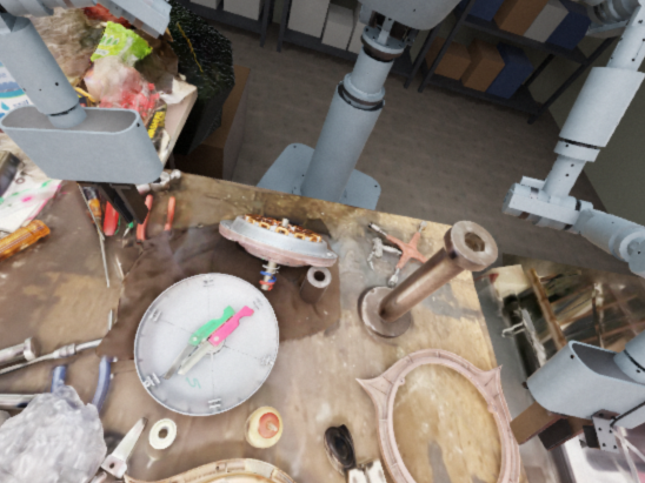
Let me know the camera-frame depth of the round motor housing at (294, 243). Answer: Roughly 0.487 m
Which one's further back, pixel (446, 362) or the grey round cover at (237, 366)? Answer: Pixel (446, 362)
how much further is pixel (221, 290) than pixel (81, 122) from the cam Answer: Roughly 0.181 m
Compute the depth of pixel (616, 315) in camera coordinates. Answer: Roughly 1.242 m
